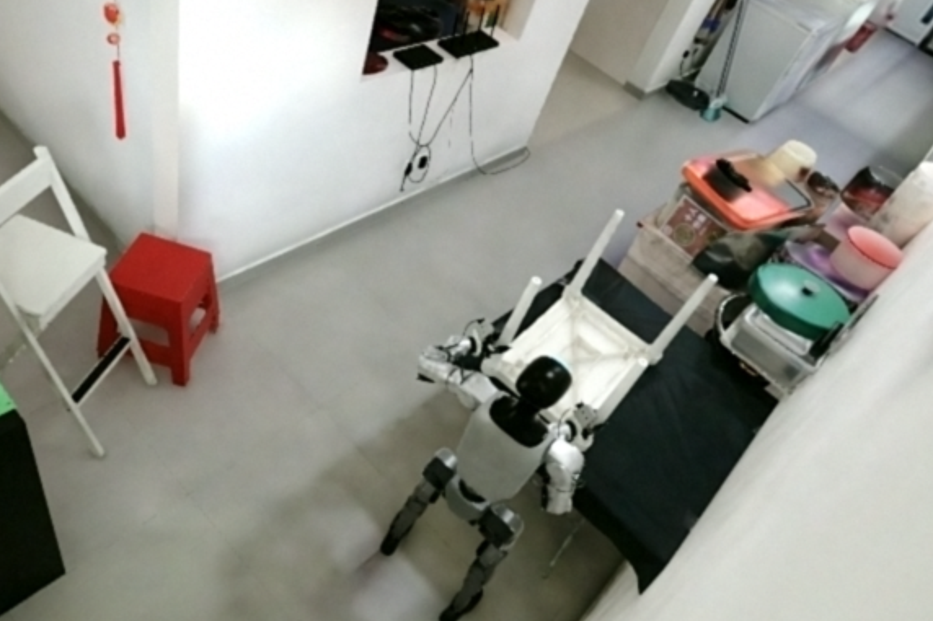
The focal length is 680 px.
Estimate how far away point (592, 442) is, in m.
2.16
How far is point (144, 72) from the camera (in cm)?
232.7
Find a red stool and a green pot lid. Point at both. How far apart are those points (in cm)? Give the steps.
Red stool: pixel (150, 259), depth ≈ 252.3 cm
Green pot lid: pixel (816, 317), depth ≈ 237.1 cm
Difference in the image plane ≈ 238.0 cm
Depth difference = 252.3 - 237.1 = 15.2 cm
Total distance = √(difference in the image plane² + depth difference²) = √(238.0² + 15.2²) = 238.5 cm
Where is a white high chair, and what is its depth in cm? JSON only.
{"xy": [15, 255], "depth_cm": 210.4}
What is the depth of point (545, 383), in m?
1.54
